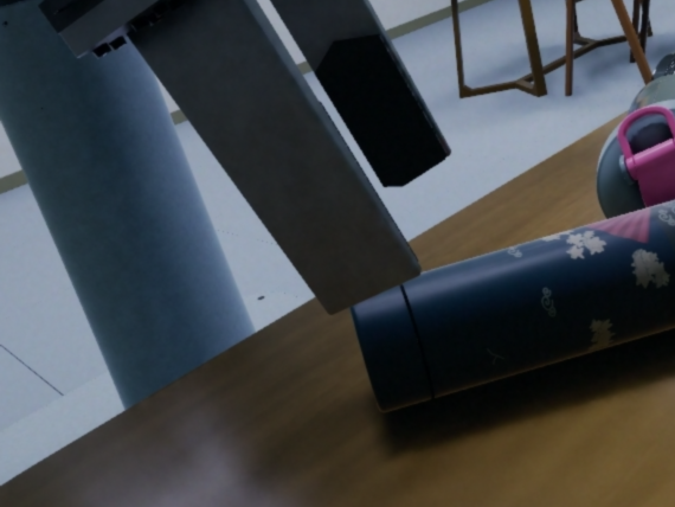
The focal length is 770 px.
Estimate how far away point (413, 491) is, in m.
0.351
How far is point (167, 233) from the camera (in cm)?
81.2
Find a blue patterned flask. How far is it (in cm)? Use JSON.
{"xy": [621, 289], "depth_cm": 37.9}
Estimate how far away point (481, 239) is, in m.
0.586
